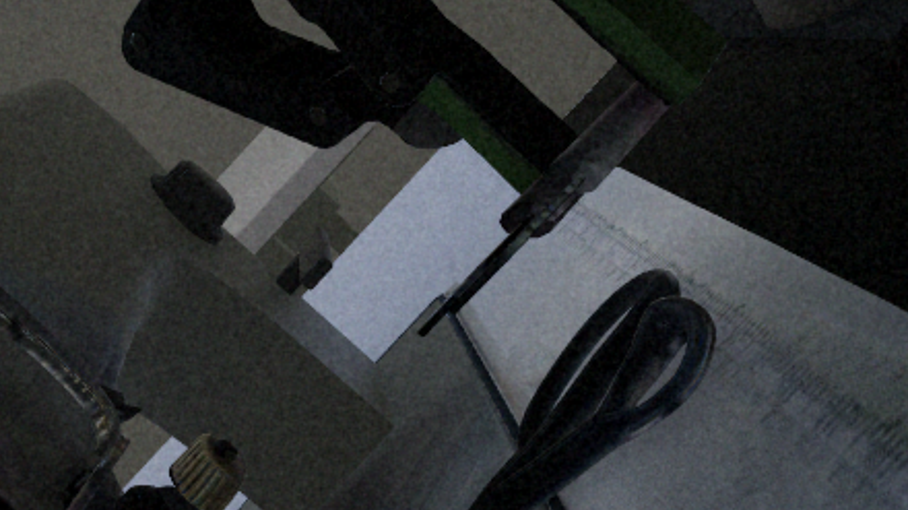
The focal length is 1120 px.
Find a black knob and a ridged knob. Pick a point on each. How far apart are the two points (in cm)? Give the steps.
Black knob: at (205, 221), depth ≈ 57.3 cm
Ridged knob: at (192, 477), depth ≈ 25.7 cm
Offset in the image plane ≈ 5.1 cm
Depth offset = 57.3 - 25.7 = 31.6 cm
Distance = sqrt(offset in the image plane^2 + depth offset^2) = sqrt(5.1^2 + 31.6^2) = 32.0 cm
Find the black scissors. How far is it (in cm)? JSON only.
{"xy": [593, 403], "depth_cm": 40.2}
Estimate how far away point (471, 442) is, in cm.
47.9
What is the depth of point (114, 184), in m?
0.514
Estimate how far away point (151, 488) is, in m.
0.269
